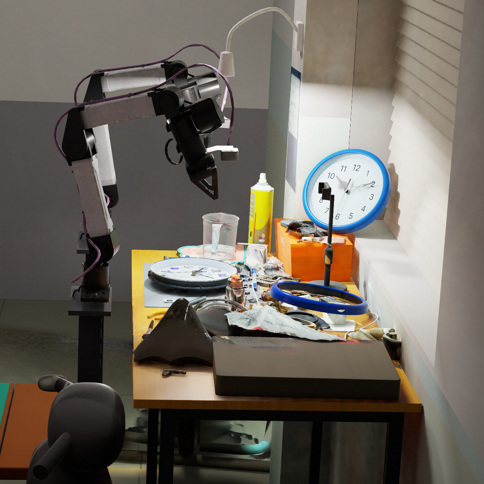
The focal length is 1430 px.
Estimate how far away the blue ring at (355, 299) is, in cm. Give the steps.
Physical span ≈ 24.6 cm
Edge pixels: (270, 288), (367, 308)
Span in the image = √((367 − 270)² + (308 − 288)²) = 99 px
Distance = focal length × physical span ÷ span in the image = 1430 × 24.6 ÷ 99 = 355.3 cm
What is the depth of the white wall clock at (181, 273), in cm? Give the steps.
Physical span ≈ 24.0 cm
Edge pixels: (147, 273), (237, 273)
Span in the image = 237 − 147 = 90 px
Distance = focal length × physical span ÷ span in the image = 1430 × 24.0 ÷ 90 = 381.3 cm
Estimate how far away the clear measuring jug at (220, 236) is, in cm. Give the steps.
Physical span ≈ 9.2 cm
Edge pixels: (203, 236), (236, 236)
Span in the image = 236 − 203 = 33 px
Distance = focal length × physical span ÷ span in the image = 1430 × 9.2 ÷ 33 = 398.7 cm
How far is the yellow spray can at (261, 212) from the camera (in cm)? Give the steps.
Physical span ≈ 6.4 cm
Edge pixels: (249, 212), (272, 213)
Span in the image = √((272 − 249)² + (213 − 212)²) = 23 px
Distance = focal length × physical span ÷ span in the image = 1430 × 6.4 ÷ 23 = 397.9 cm
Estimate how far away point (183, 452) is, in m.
4.674
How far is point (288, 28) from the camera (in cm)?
568.1
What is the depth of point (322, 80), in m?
4.032
